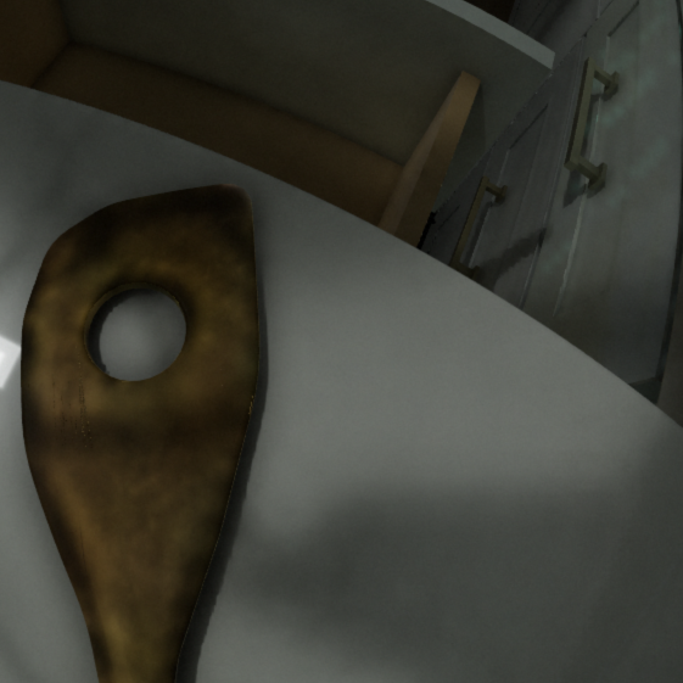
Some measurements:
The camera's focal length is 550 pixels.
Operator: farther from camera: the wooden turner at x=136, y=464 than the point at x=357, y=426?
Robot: No.
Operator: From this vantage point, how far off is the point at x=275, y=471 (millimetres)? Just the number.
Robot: 130
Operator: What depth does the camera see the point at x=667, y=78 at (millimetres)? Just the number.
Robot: 333
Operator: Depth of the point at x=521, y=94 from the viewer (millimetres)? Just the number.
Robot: 293
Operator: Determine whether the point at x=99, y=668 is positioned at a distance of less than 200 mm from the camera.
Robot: Yes.
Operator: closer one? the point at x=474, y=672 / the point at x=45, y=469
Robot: point at x=45, y=469
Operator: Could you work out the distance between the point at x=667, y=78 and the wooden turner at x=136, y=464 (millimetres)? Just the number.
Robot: 433
